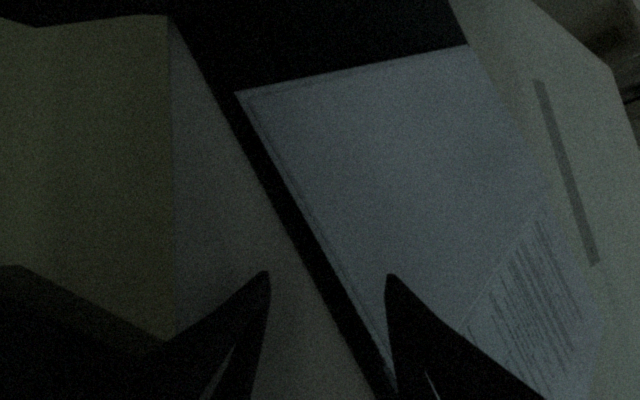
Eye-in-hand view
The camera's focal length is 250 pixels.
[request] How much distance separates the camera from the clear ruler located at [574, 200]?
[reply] 14.9 in.
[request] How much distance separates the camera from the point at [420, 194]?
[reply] 7.2 in.
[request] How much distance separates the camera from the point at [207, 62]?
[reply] 5.5 in.
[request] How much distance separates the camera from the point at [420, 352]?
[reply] 2.6 in.
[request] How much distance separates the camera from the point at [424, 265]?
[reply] 6.6 in.
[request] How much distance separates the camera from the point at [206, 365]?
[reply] 2.3 in.
